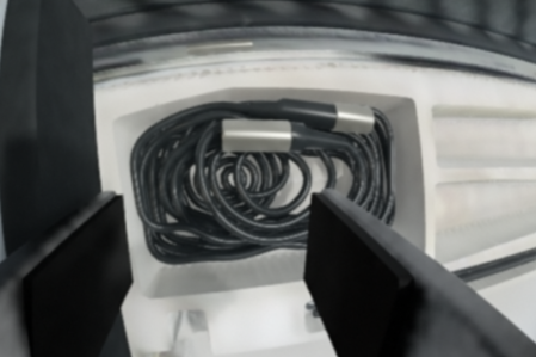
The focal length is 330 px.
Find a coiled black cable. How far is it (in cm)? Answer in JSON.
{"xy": [322, 139], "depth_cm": 17.3}
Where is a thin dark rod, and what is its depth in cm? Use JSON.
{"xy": [492, 269], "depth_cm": 20.4}
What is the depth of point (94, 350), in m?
0.06
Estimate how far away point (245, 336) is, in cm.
19.2
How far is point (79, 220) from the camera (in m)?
0.07
